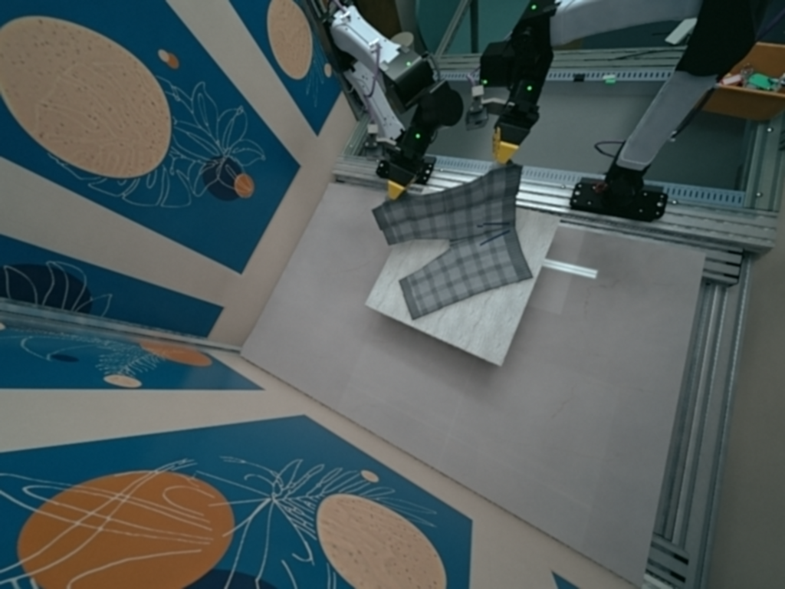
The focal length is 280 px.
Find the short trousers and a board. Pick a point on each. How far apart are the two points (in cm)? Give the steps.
Short trousers: pixel (468, 215), depth ~ 65.3 cm
Board: pixel (489, 323), depth ~ 62.3 cm
Gap in the image plane ~ 25.4 cm
Depth gap = 65.3 - 62.3 = 3.0 cm
Straight-line distance = sqrt(gap in the image plane**2 + depth gap**2) = sqrt(25.4**2 + 3.0**2) = 25.6 cm
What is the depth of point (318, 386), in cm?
80.2
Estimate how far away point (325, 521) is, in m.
0.333
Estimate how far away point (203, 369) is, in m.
0.664
